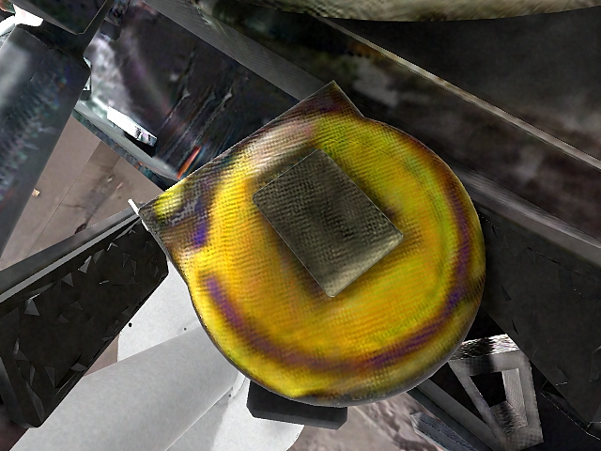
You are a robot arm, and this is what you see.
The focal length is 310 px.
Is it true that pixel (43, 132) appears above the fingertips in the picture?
Yes.
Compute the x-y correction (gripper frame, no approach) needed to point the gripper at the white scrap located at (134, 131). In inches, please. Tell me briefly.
About 3 inches to the left and 1 inch up.
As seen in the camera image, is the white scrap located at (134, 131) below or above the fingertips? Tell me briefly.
In the camera image, the white scrap located at (134, 131) is above the fingertips.
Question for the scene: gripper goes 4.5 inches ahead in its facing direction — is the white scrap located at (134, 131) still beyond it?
no
